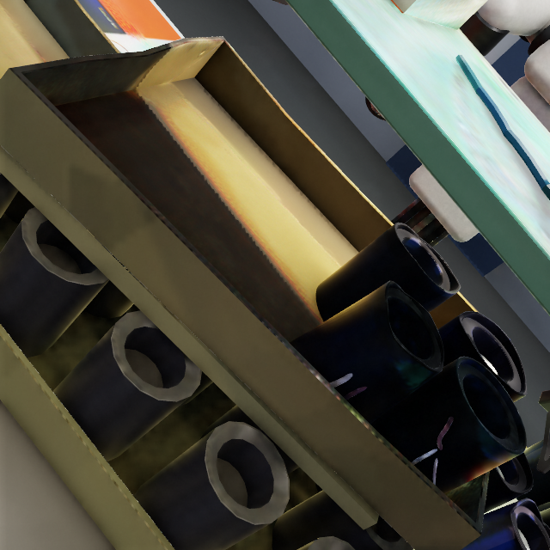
Could you check if the brown box at (162, 127) is closer to the camera than 35 centimeters?
=> No
Find the distance between point (43, 114) and the camera. [cm]
=> 46.1
depth from camera for point (457, 492)
[cm]
=> 57.9
Which is further off, point (192, 461) or point (204, 79)?
=> point (204, 79)
